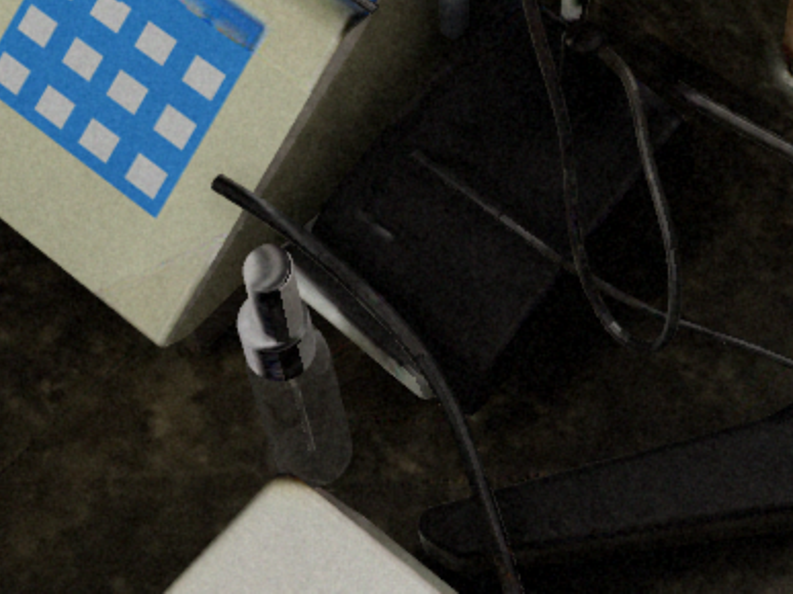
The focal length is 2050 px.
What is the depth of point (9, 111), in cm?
69.2
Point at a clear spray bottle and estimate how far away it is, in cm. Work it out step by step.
Pixel: (314, 439)
Endpoints: (262, 422), (341, 397)
Apparent size = √((341 - 262)² + (422 - 397)²) = 83 px
Actual size ≈ 2.5 cm
Distance = focal length · actual size / apparent size = 2050 · 2.5 / 83 = 61.7 cm
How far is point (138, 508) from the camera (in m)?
0.655
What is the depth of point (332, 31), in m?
0.645
